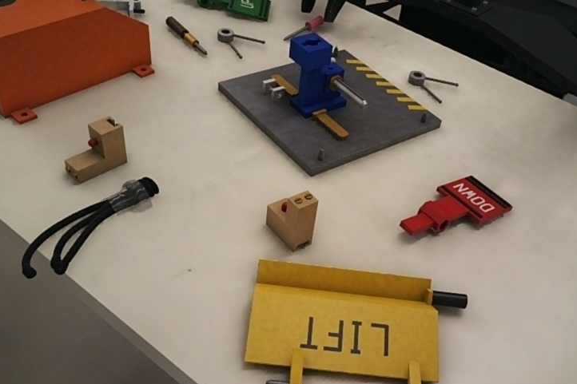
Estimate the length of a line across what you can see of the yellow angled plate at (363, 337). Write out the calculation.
True size ≈ 16.6 cm
Edge pixels: (249, 324), (438, 346)
Apparent size = √((438 - 249)² + (346 - 324)²) = 190 px
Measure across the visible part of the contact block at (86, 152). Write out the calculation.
True size ≈ 6.7 cm
Edge pixels: (64, 163), (123, 136)
Apparent size = √((123 - 64)² + (163 - 136)²) = 65 px
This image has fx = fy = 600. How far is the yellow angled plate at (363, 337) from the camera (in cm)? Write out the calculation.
Depth = focal length × true size / apparent size = 600 × 16.6 / 190 = 52.4 cm
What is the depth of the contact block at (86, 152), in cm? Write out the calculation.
Depth = focal length × true size / apparent size = 600 × 6.7 / 65 = 61.8 cm
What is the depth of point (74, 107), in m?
0.734
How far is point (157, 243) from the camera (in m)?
0.597
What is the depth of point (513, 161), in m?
0.772
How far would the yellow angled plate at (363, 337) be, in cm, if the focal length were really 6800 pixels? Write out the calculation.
Depth = focal length × true size / apparent size = 6800 × 16.6 / 190 = 594.1 cm
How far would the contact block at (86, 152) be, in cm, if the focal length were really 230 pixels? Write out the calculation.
Depth = focal length × true size / apparent size = 230 × 6.7 / 65 = 23.7 cm
